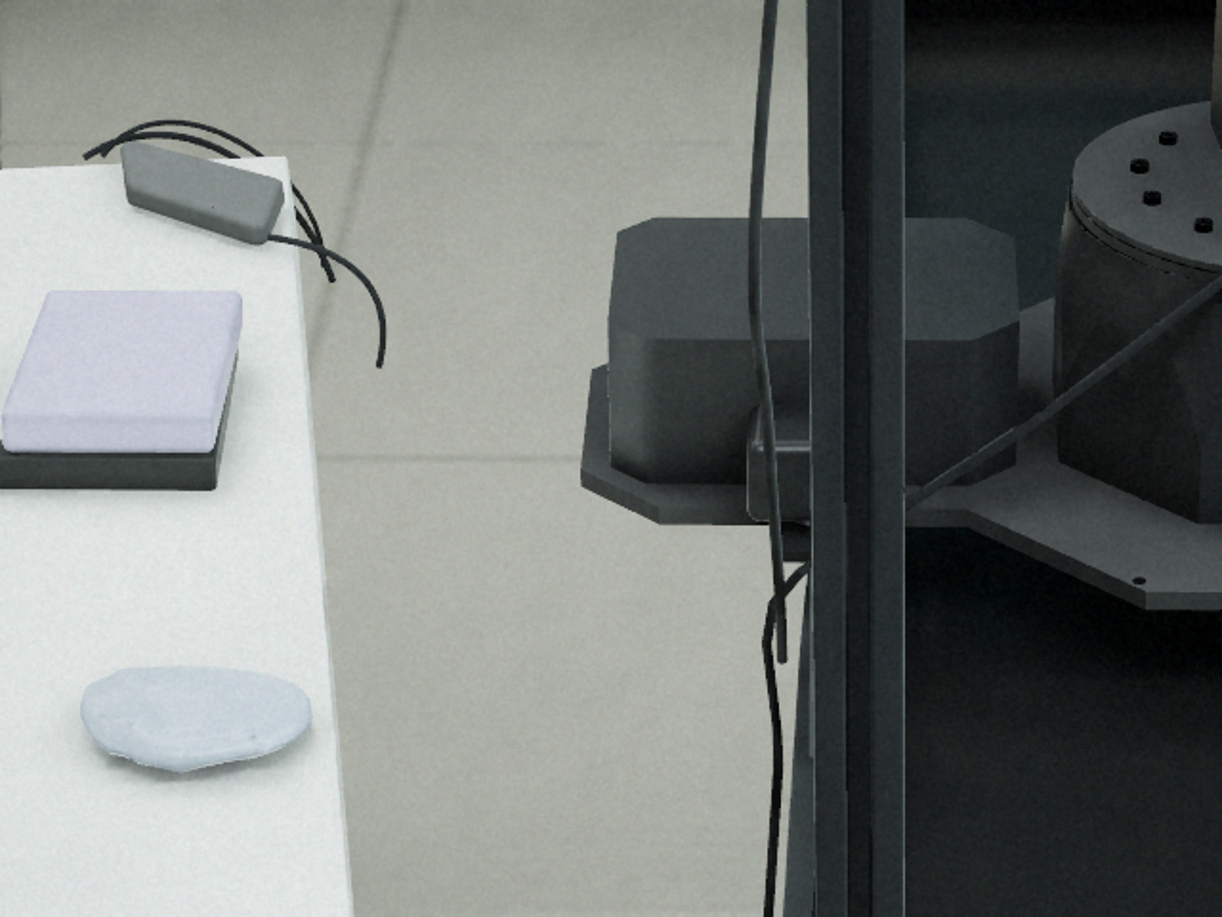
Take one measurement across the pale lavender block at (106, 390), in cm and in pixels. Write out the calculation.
Real span ~ 7.0 cm
Endpoints: (10, 390), (232, 390)
Apparent span = 232 - 10 = 222 px
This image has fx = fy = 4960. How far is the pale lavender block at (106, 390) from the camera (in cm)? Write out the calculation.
Depth = focal length * real span / apparent span = 4960 * 7.0 / 222 = 156.4 cm
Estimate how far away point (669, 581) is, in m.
2.970
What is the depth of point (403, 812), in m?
2.737
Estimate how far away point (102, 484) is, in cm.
151.5
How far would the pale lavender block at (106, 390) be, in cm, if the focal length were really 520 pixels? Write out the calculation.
Depth = focal length * real span / apparent span = 520 * 7.0 / 222 = 16.4 cm
